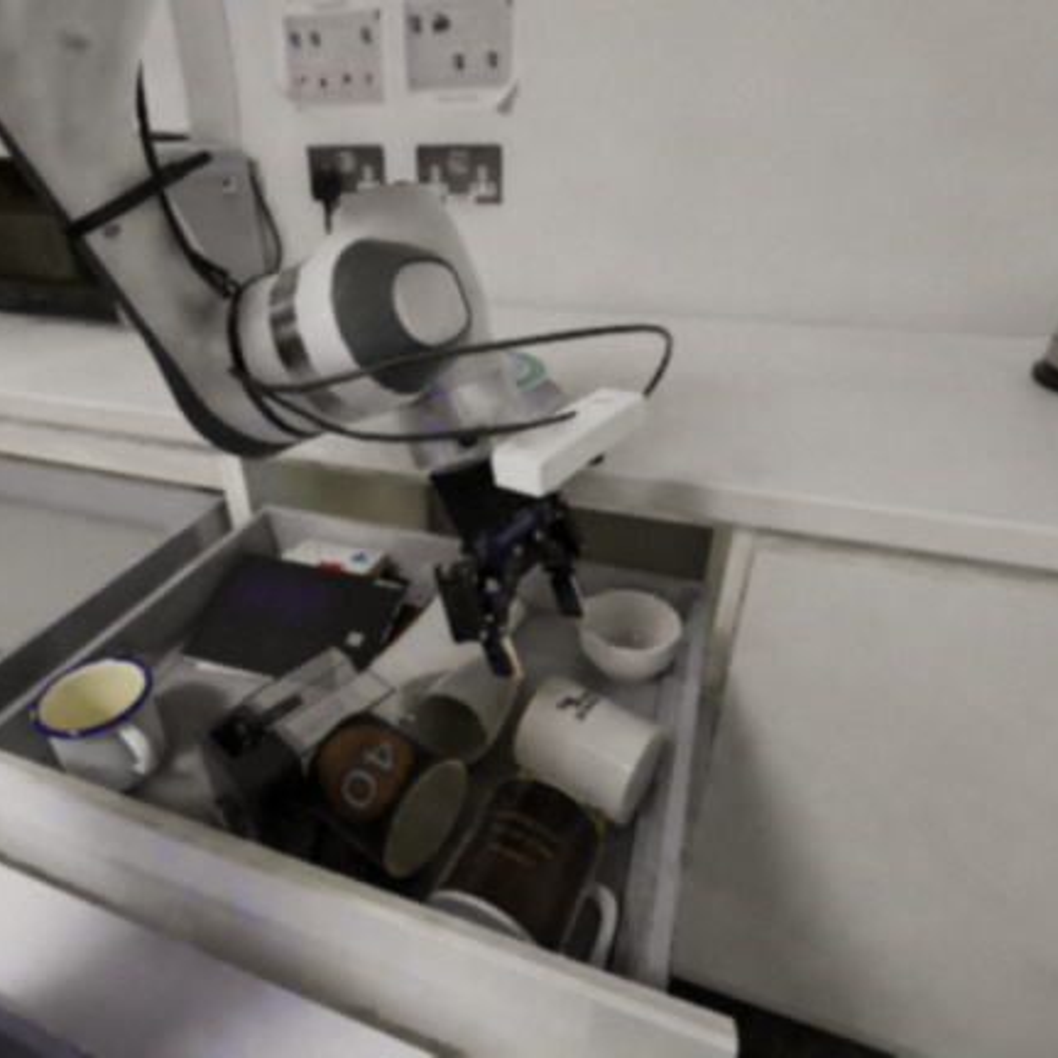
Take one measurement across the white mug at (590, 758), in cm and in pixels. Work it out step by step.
Real size ≈ 11.8 cm
Endpoints: (521, 722), (648, 788)
Size in the image = √((648 − 521)² + (788 − 722)²) = 143 px
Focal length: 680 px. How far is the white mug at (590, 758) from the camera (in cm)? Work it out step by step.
Depth = focal length × real size ÷ size in the image = 680 × 11.8 ÷ 143 = 56.1 cm
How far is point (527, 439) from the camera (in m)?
0.420
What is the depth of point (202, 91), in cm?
110.6
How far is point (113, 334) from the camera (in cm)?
111.2
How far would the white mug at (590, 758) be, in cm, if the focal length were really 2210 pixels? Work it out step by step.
Depth = focal length × real size ÷ size in the image = 2210 × 11.8 ÷ 143 = 182.4 cm
